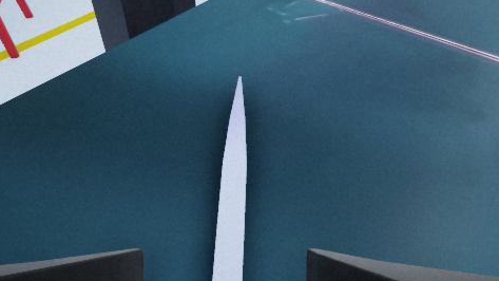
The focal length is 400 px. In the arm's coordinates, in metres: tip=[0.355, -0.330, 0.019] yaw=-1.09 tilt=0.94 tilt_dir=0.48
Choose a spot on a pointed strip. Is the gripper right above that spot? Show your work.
Pointed strip: at (229, 249)
Going straight down, the gripper lands: below the picture
Error right in the picture ≈ -0.001 m
Error up in the picture ≈ 0.016 m
Picture right, in the arm's axes = (cos(yaw), sin(yaw)) = (cos(-1.09), sin(-1.09)) = (0.462, -0.887)
Picture up, in the arm's axes = (-sin(yaw), cos(yaw)) = (0.887, 0.462)
Move = error right × picture right + error up × picture up = -0.001 × (0.462, -0.887) + 0.016 × (0.887, 0.462) = (0.014, 0.008) m
Target = tip + move = (0.355, -0.330) + (0.014, 0.008) = (0.369, -0.322) m
Distance to move = √(0.014² + 0.008²) = 0.016 m
Lined up (within 0.02 m)? 0.016 < 0.02, so yes
